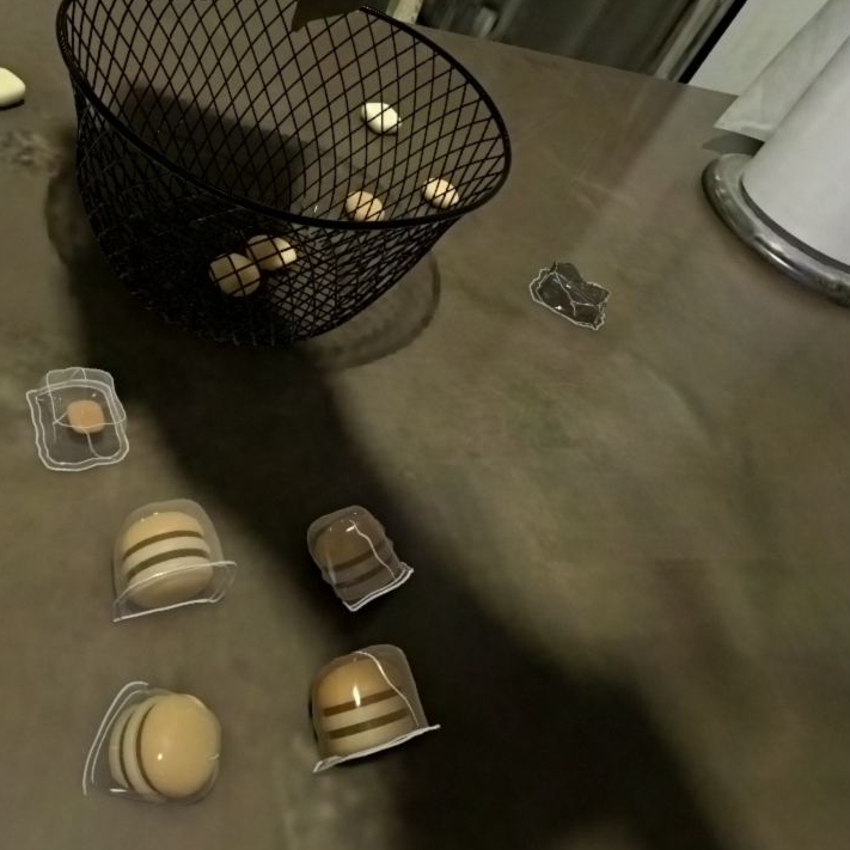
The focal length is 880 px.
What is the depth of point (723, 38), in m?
0.964
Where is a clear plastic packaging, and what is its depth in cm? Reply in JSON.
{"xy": [96, 422], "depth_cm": 31.8}
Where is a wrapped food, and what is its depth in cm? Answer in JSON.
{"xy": [167, 561], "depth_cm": 27.6}
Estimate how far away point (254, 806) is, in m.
0.265
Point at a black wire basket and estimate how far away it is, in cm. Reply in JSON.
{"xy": [84, 90], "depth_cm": 29.7}
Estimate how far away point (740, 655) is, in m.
0.382
